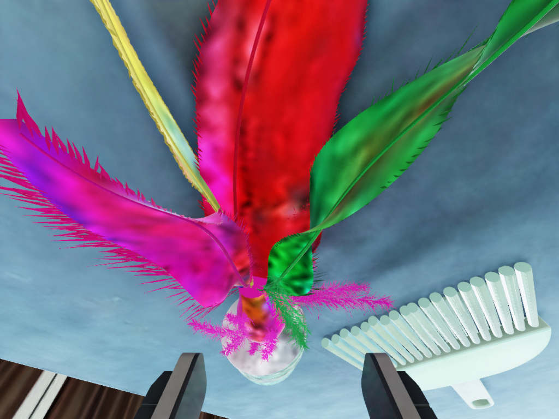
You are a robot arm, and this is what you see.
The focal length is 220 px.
Ranking the colourful feathery ornament @ <275, 174> and the pale green hand brush @ <469, 361> by depth, the farther comes out as the pale green hand brush.
The colourful feathery ornament @ <275, 174> and the pale green hand brush @ <469, 361> sit about 7.7 in from each other.
The z-distance from the camera to the spot at pixel <15, 220> is 3.7 in.
From the lens, the spot at pixel <539, 283> is about 4.9 in away.
